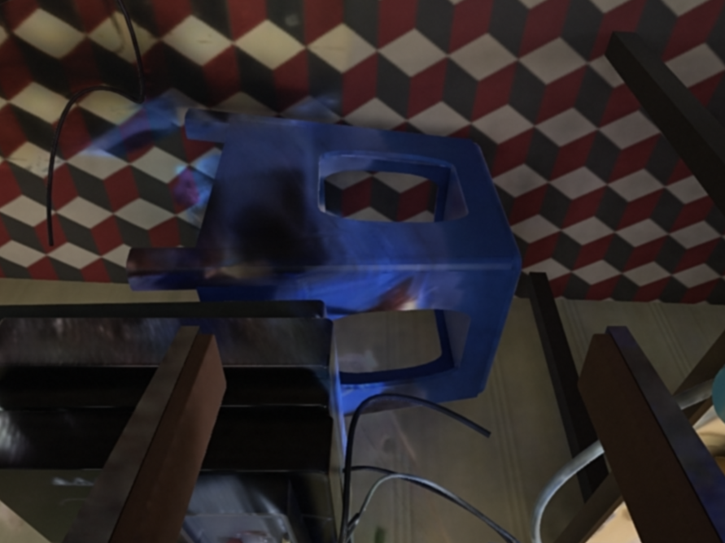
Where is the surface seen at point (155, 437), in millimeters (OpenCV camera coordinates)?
(-32, 26, 83)

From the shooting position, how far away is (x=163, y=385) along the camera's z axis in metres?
0.092

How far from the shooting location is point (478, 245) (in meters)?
0.644

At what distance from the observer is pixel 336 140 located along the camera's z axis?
2.611 feet

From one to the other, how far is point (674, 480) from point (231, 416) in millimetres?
439

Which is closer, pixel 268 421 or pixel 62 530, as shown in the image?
pixel 268 421

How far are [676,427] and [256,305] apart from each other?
0.501 meters

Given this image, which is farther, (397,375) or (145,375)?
(397,375)

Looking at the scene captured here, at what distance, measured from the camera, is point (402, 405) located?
815mm

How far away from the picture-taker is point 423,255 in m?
0.621

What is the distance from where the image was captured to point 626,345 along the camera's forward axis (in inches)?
3.84

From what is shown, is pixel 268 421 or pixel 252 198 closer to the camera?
pixel 268 421

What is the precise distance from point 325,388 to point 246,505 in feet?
0.376

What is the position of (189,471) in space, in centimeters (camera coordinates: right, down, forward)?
(-2.9, 3.4, 9.0)

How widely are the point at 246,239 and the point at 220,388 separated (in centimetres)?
52.1

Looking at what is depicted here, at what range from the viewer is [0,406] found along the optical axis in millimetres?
479

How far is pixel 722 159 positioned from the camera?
20.35 inches
